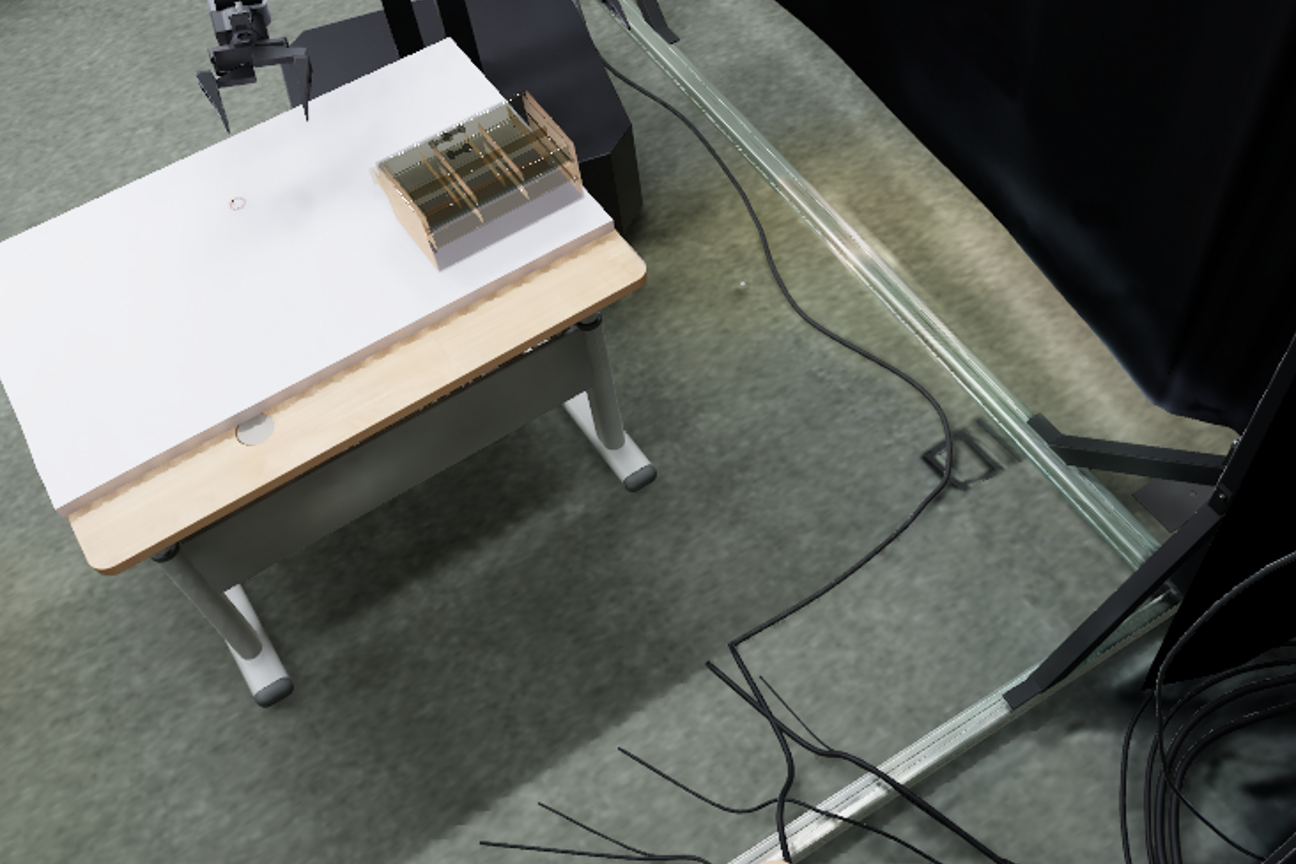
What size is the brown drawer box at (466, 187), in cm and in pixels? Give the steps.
Real span ≈ 26.4 cm
Edge pixels: (398, 222), (568, 137)
Span in pixels = √((568 − 398)² + (222 − 137)²) = 190 px
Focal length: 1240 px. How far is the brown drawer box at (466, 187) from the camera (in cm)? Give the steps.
Depth = focal length × real span / span in pixels = 1240 × 26.4 / 190 = 172.3 cm
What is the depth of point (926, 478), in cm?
216.1
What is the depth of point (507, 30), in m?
2.511
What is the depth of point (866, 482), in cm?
216.5
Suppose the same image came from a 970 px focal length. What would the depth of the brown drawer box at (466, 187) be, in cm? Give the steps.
Depth = focal length × real span / span in pixels = 970 × 26.4 / 190 = 134.8 cm
